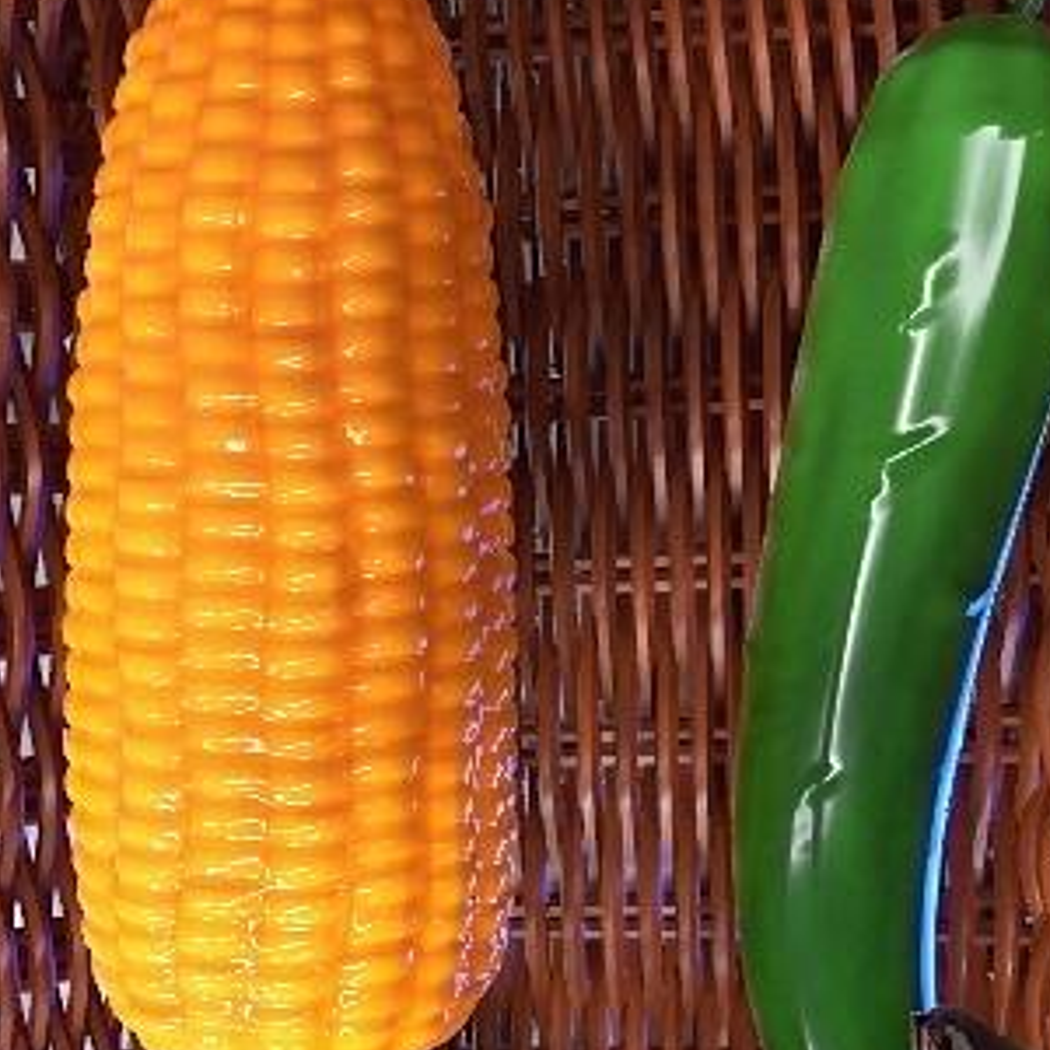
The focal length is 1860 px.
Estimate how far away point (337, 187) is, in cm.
19.1
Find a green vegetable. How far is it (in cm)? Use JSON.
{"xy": [932, 393], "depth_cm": 19.2}
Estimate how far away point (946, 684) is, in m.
0.205
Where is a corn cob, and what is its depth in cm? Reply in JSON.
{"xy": [323, 705], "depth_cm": 19.5}
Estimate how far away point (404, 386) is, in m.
0.196
